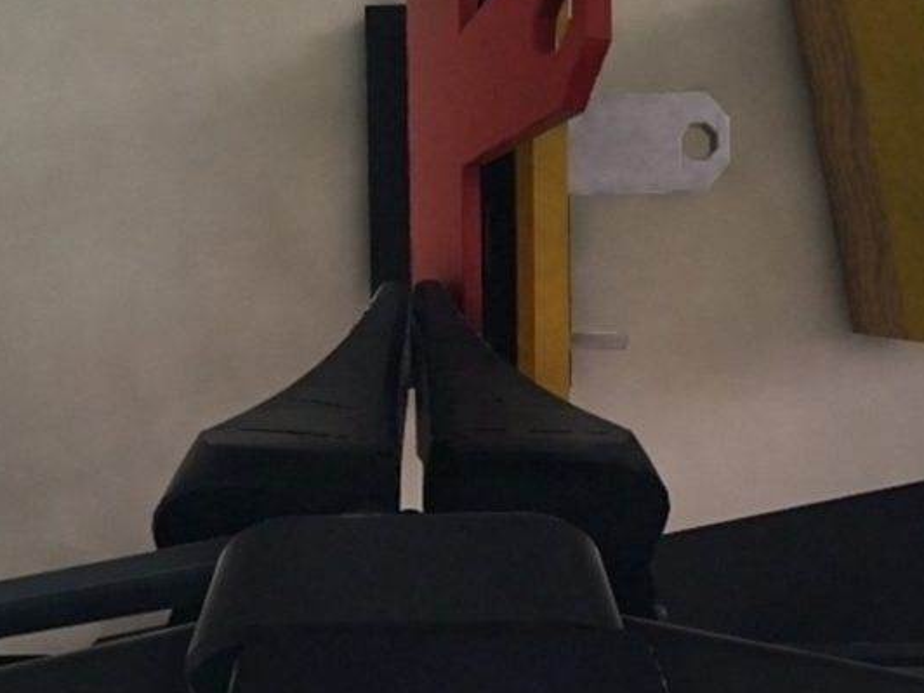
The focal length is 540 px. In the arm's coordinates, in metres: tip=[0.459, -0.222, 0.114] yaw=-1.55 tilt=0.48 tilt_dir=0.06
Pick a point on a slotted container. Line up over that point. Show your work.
Slotted container: pixel (884, 136)
Going straight down, the gripper lands at: (415, 308)
Gap right in the picture ≈ 0.188 m
Gap up in the picture ≈ 0.060 m
Picture right, in the arm's axes = (cos(yaw), sin(yaw)) = (cos(-1.55), sin(-1.55)) = (0.021, -1.000)
Picture up, in the arm's axes = (-sin(yaw), cos(yaw)) = (1.000, 0.021)
Move = gap right × picture right + gap up × picture up = 0.188 × (0.021, -1.000) + 0.060 × (1.000, 0.021) = (0.064, -0.187) m
New position = tip + move = (0.459, -0.222) + (0.064, -0.187) = (0.523, -0.409) m
Distance to move = √(0.064² + (-0.187)²) = 0.198 m
Lined up before moving (within 0.02 m)? 0.198 ≥ 0.02, so no
